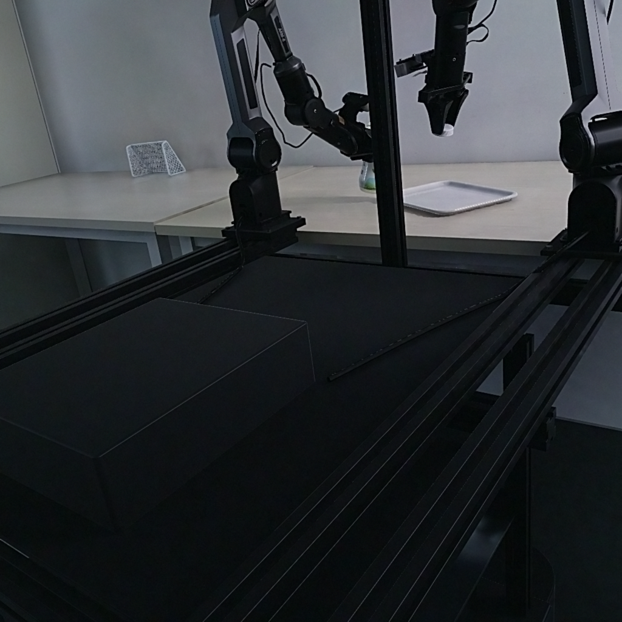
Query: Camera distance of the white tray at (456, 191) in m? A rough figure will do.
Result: 1.4 metres
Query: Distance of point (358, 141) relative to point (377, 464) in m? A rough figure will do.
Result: 0.9 metres
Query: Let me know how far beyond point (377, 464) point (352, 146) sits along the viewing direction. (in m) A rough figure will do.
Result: 0.8 metres
